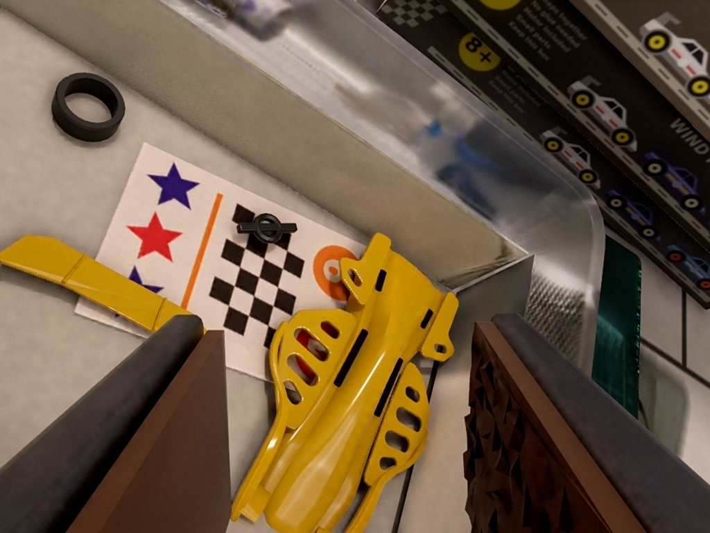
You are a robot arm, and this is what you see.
Q: Q: distance between the black tyre ring near column 75, row 128 and the yellow body shell near column 399, row 303?
A: 0.120 m
Q: From the camera's point of view, is the yellow body shell near column 399, row 303 or the surface at column 573, row 227 farther away?
A: the surface at column 573, row 227
Q: Are the camera and the black tyre ring near column 75, row 128 separated by more than 0.3 m? True or false?
A: false
Q: how far away is the surface at column 146, row 317 from the camera in this shot
A: 0.198 m
Q: Now find how far the surface at column 203, row 358 is from the surface at column 82, row 354.
A: 0.136 m
